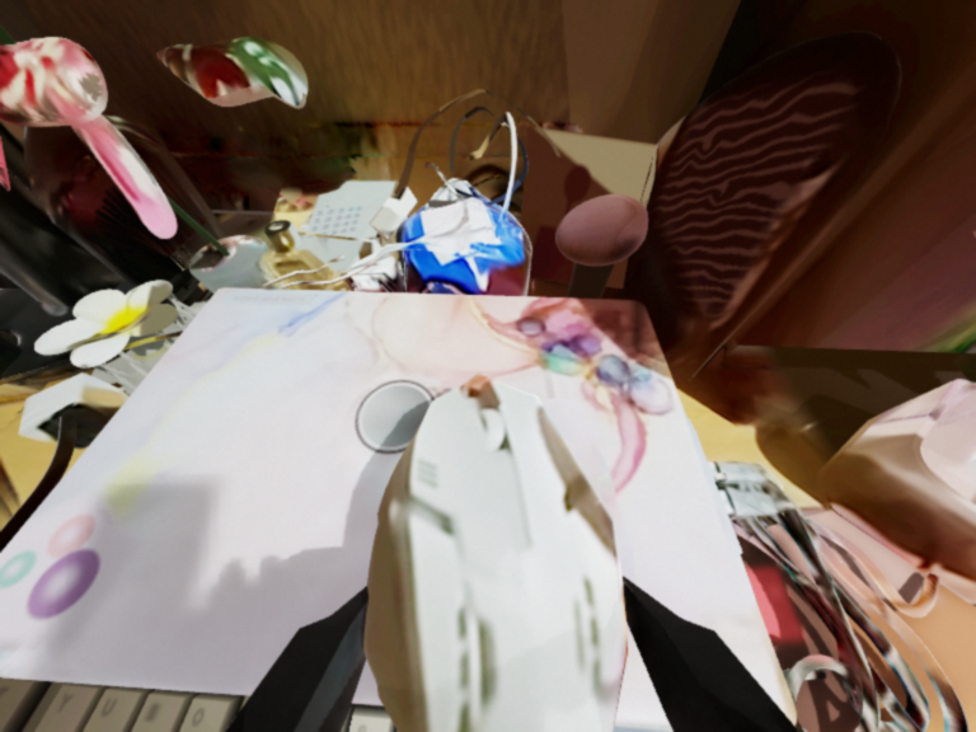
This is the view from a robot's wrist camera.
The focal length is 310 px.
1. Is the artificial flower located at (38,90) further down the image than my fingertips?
no
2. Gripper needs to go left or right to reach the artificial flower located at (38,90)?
left
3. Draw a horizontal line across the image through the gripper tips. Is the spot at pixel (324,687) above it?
no
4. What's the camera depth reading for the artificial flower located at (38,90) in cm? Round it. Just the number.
16
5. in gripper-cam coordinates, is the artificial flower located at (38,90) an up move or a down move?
up
